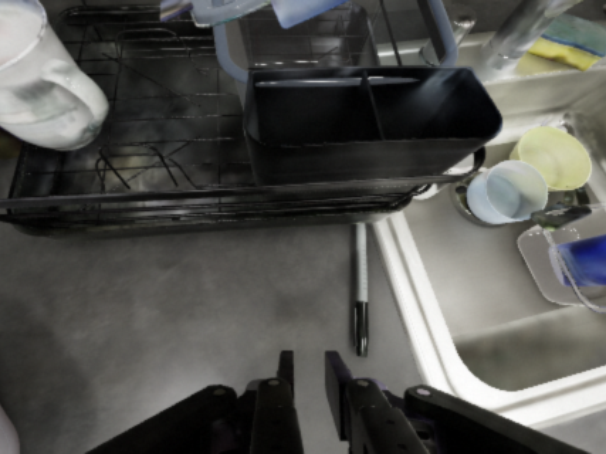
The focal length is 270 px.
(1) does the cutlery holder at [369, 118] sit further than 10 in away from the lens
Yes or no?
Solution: No.
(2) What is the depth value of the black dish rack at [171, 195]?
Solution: It's roughly 16.3 cm from the lens.
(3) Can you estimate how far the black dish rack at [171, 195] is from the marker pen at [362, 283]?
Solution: That's roughly 19.4 cm.
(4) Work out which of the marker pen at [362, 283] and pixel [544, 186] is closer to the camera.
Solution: The marker pen at [362, 283], it seems.
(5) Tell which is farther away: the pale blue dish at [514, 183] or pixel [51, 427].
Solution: The pale blue dish at [514, 183] is more distant.
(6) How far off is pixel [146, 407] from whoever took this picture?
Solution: Approximately 22.6 cm.
